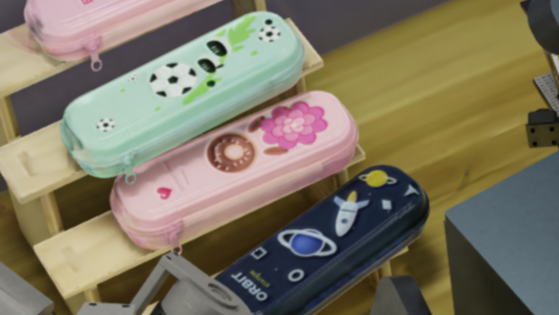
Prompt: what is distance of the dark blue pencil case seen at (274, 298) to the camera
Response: Looks like 2.1 metres.

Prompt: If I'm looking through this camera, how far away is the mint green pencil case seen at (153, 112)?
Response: The mint green pencil case seen at (153, 112) sits about 2.1 metres away.

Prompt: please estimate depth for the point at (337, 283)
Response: Roughly 2.2 metres.

